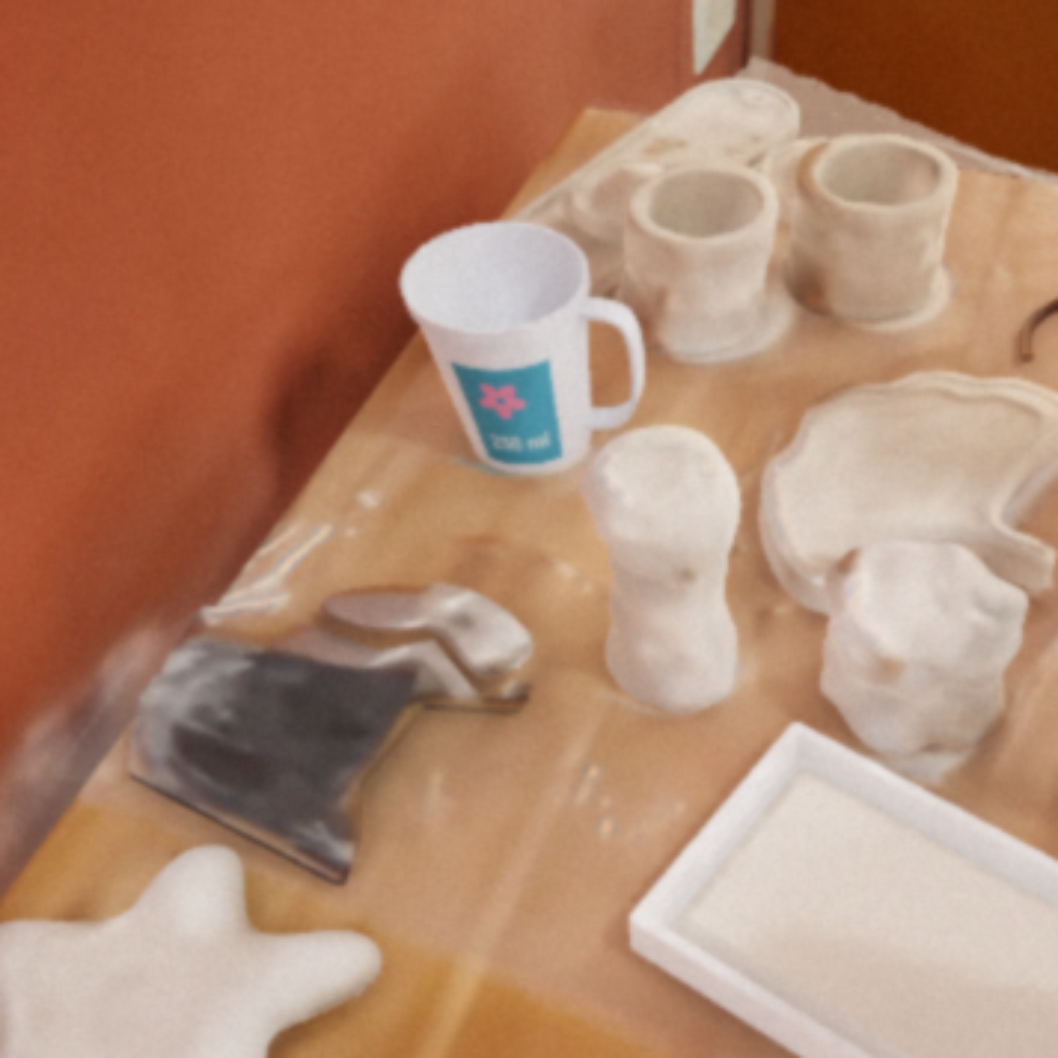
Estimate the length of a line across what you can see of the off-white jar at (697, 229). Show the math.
Physical size ≈ 10.3 cm
Endpoints: (685, 356), (705, 161)
Size in the image = sqrt((705 - 685)^2 + (356 - 161)^2) = 196 px
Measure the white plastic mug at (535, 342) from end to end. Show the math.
Physical size ≈ 11.7 cm
Endpoints: (478, 223), (585, 447)
Size in the image = sqrt((585 - 478)^2 + (447 - 223)^2) = 248 px
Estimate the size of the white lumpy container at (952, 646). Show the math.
Physical size ≈ 8.2 cm
Endpoints: (920, 748), (927, 544)
Size in the image = sqrt((927 - 920)^2 + (748 - 544)^2) = 204 px
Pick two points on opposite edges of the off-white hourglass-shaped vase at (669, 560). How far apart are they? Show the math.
Physical size ≈ 12.2 cm
Endpoints: (649, 428), (694, 713)
Size in the image = sqrt((694 - 649)^2 + (713 - 428)^2) = 289 px
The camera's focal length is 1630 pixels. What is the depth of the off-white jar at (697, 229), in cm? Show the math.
Depth = focal length * physical size / size in the image = 1630 * 10.3 / 196 = 85.7 cm
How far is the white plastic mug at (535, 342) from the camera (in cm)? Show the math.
Depth = focal length * physical size / size in the image = 1630 * 11.7 / 248 = 76.9 cm
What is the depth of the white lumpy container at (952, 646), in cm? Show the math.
Depth = focal length * physical size / size in the image = 1630 * 8.2 / 204 = 65.5 cm
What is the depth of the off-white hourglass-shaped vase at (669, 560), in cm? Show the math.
Depth = focal length * physical size / size in the image = 1630 * 12.2 / 289 = 68.8 cm
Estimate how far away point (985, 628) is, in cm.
62.9
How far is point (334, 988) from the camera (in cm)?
56.4
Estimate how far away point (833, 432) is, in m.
0.773
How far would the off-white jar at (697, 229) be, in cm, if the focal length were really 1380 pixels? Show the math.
Depth = focal length * physical size / size in the image = 1380 * 10.3 / 196 = 72.5 cm
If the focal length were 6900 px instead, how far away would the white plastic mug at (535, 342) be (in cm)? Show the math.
Depth = focal length * physical size / size in the image = 6900 * 11.7 / 248 = 325.5 cm
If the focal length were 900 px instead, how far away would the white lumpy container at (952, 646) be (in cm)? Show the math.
Depth = focal length * physical size / size in the image = 900 * 8.2 / 204 = 36.2 cm
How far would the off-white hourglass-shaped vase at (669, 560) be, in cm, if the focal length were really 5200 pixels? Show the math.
Depth = focal length * physical size / size in the image = 5200 * 12.2 / 289 = 219.5 cm
